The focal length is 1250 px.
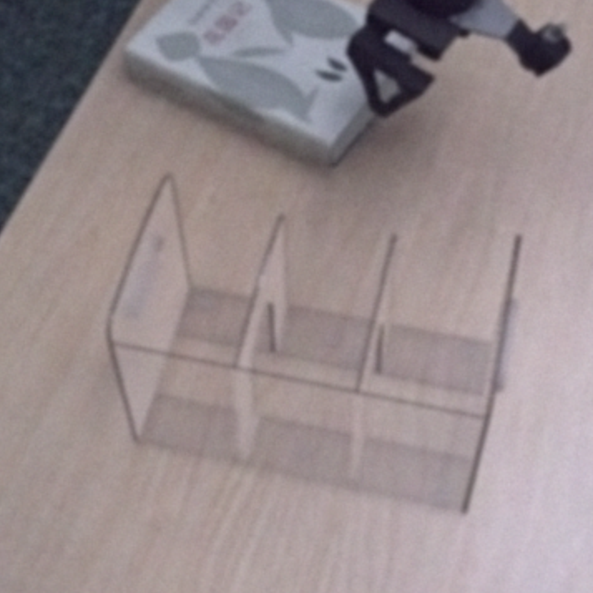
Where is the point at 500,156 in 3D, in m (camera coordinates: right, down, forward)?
(0.168, -0.115, 1.044)

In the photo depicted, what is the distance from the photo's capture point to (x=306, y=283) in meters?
0.970

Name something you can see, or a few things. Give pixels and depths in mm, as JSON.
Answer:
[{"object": "white hardcover book", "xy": [261, 85], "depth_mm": 1043}]

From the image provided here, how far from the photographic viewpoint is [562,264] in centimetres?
97.9

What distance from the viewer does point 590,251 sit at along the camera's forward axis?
0.987m

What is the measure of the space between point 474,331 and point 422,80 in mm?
190

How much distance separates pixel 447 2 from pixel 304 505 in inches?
14.57

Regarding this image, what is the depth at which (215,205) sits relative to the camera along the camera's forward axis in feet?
3.333

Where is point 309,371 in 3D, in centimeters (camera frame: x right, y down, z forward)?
(0.9, 5.5, 92.4)

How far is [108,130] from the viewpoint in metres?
1.065

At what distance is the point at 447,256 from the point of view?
98.4cm

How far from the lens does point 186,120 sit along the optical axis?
107.1 centimetres

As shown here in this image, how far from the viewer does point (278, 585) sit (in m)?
0.827
